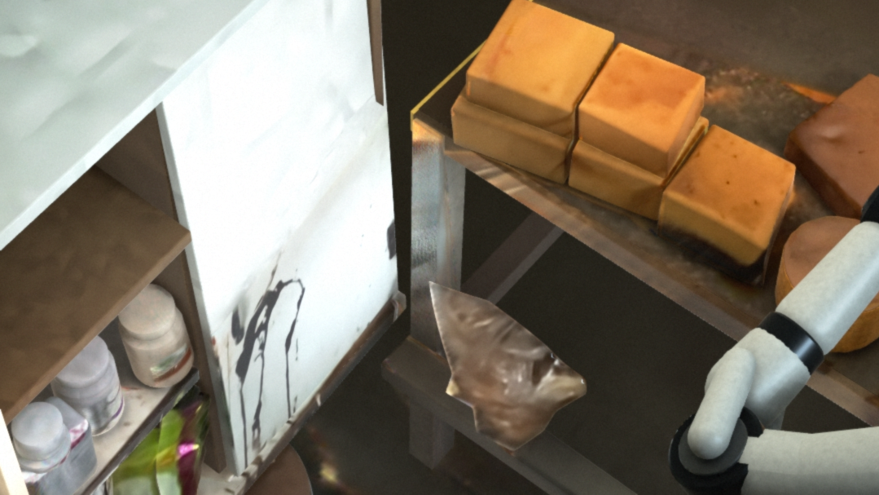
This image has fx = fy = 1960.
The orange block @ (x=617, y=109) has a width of 13 cm.
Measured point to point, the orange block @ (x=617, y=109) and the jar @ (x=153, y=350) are 58 cm apart.
